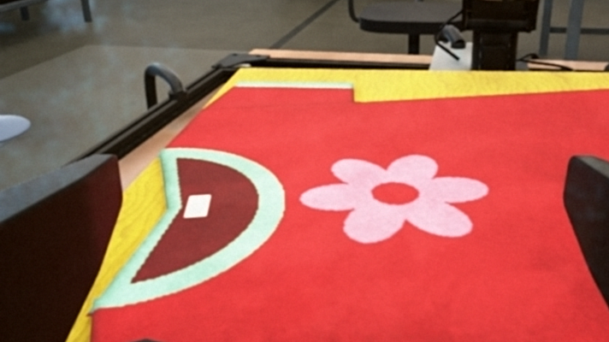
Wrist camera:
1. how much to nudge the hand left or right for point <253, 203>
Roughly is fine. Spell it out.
four centimetres left
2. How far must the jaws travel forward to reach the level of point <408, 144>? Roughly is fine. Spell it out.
twenty-six centimetres
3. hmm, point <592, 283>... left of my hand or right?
right
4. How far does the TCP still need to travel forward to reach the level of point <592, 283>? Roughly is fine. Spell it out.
eleven centimetres
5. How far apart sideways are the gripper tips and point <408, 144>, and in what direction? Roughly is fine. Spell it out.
five centimetres right
